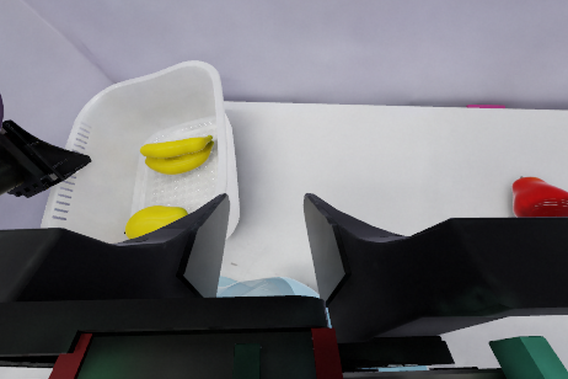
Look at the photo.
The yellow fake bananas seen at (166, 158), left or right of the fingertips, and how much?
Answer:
21.1 centimetres to the left
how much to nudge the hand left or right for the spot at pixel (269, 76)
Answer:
0.8 centimetres to the right
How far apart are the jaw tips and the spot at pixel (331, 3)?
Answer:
31.5 centimetres
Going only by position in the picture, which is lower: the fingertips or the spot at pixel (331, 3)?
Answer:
the fingertips
